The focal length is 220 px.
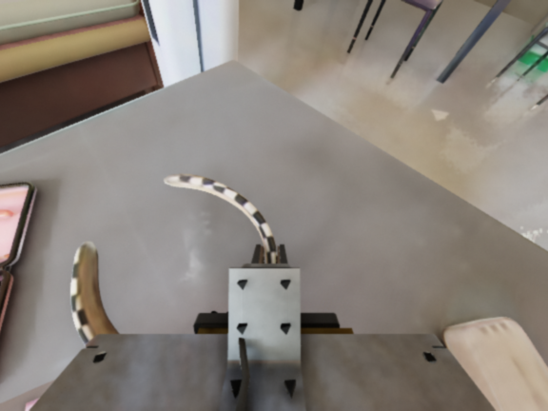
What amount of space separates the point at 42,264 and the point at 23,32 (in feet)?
2.38

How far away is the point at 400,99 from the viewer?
4.631 ft

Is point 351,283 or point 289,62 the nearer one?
point 351,283

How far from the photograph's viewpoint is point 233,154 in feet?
1.12

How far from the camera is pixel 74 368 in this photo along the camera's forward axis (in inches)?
3.21

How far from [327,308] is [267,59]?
61.89 inches

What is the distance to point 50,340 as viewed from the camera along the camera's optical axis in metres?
0.19

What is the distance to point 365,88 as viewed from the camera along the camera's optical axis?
1418 mm

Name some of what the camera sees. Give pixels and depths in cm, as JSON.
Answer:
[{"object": "dining chair", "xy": [432, 6], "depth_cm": 121.6}]

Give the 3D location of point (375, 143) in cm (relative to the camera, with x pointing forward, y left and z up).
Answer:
(113.6, -52.4, 32.4)

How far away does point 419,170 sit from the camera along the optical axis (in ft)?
3.54

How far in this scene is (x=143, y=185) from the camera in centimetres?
28.7

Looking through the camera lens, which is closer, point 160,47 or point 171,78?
point 160,47

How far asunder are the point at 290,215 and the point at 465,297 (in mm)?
244

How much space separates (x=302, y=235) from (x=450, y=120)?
1.63 metres

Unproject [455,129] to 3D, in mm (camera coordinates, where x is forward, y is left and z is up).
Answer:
(1326, -1098, 459)

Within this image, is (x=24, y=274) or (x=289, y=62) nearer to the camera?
(x=24, y=274)

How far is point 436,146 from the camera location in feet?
3.95
